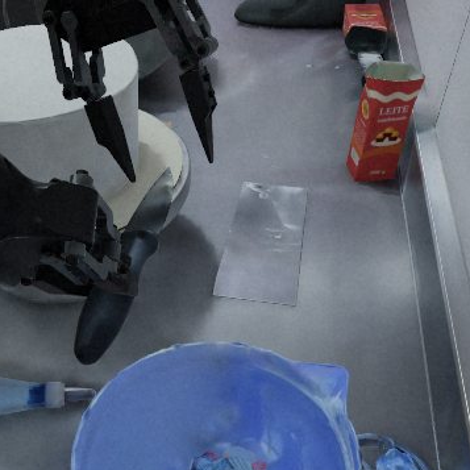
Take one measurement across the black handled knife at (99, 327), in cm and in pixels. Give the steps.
Real size ≈ 2.5 cm
Endpoints: (77, 320), (118, 333)
Size in pixels = √((118 - 77)² + (333 - 320)²) = 43 px
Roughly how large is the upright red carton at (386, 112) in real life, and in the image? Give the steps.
Real size ≈ 14.4 cm
Endpoints: (373, 180), (397, 62)
Size in pixels = √((397 - 373)² + (180 - 62)²) = 120 px
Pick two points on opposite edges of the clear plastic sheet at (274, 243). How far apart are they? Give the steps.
Real size ≈ 8.7 cm
Endpoints: (228, 238), (301, 247)
Size in pixels = √((301 - 228)² + (247 - 238)²) = 74 px
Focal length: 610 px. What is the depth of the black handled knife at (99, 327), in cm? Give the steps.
Depth = focal length · real size / size in pixels = 610 · 2.5 / 43 = 35.5 cm
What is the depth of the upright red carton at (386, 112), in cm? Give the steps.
Depth = focal length · real size / size in pixels = 610 · 14.4 / 120 = 73.2 cm
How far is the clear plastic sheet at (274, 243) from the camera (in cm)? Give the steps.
Depth = focal length · real size / size in pixels = 610 · 8.7 / 74 = 71.7 cm
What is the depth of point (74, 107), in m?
0.503
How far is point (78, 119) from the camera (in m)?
0.505
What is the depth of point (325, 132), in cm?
89.4
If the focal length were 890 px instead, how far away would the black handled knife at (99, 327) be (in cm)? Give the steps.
Depth = focal length · real size / size in pixels = 890 · 2.5 / 43 = 51.7 cm
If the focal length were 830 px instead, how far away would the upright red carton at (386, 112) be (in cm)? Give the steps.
Depth = focal length · real size / size in pixels = 830 · 14.4 / 120 = 99.6 cm
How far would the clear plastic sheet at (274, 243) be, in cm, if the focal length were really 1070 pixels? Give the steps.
Depth = focal length · real size / size in pixels = 1070 · 8.7 / 74 = 125.8 cm
